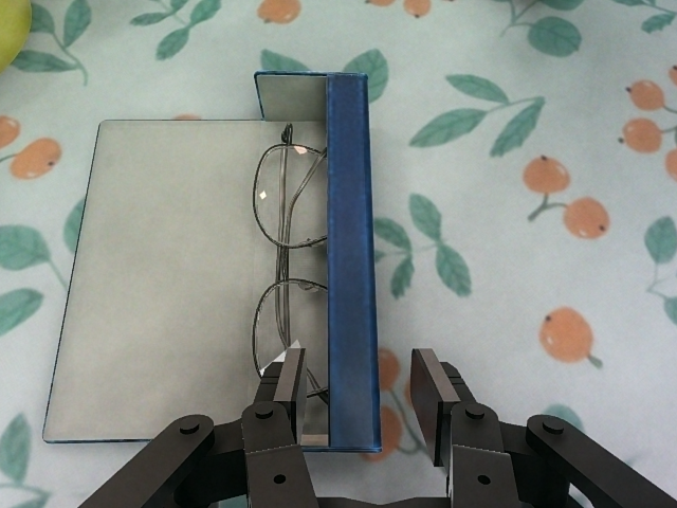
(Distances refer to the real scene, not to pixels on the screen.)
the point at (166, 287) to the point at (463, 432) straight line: 14.7 centimetres
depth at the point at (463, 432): 10.6 centimetres
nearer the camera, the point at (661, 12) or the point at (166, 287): The point at (166, 287)
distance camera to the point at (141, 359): 18.6 centimetres
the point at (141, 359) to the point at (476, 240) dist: 16.7 centimetres
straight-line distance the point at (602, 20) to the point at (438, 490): 27.5 centimetres
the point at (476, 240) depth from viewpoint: 20.8 centimetres
